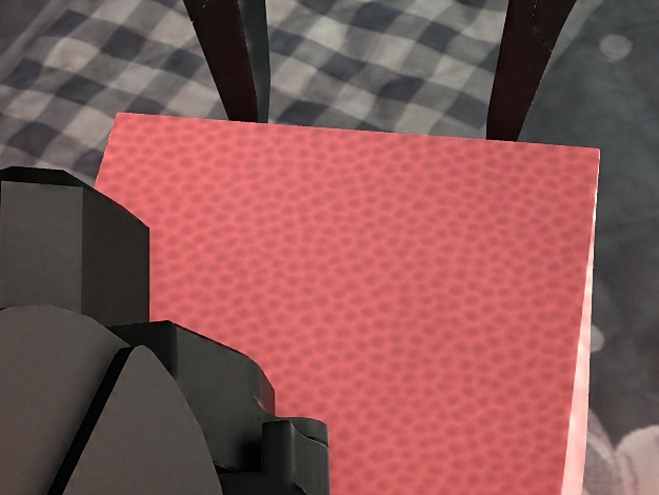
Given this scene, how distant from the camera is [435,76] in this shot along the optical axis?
0.67m

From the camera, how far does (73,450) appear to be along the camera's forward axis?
0.26 metres

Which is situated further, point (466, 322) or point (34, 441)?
point (466, 322)

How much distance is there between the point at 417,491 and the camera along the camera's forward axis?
45.2 cm

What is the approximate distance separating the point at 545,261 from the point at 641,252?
14.2 centimetres

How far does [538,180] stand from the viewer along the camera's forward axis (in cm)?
50.3

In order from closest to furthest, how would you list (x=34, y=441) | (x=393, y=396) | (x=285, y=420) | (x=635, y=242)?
1. (x=34, y=441)
2. (x=285, y=420)
3. (x=393, y=396)
4. (x=635, y=242)

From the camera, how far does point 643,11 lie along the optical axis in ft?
2.26

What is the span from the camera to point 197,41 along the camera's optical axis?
2.254 feet

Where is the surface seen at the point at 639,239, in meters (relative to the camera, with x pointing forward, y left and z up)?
(0.629, -0.076, 0.002)

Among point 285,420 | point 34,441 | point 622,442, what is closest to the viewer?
point 34,441

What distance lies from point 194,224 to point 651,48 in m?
0.21

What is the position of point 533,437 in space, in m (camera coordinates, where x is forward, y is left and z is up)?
(0.459, -0.037, -0.034)

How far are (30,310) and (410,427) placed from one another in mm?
211

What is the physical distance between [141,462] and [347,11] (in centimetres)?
43.6

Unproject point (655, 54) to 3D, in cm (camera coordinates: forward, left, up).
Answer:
(67.4, -8.6, 5.1)

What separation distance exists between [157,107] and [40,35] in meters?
0.05

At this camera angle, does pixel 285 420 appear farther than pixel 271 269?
No

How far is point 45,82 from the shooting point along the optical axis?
0.68 meters

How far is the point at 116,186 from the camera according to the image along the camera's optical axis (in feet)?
1.66

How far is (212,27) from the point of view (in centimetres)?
54.0

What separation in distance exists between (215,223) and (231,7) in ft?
0.19

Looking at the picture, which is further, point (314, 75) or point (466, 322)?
point (314, 75)
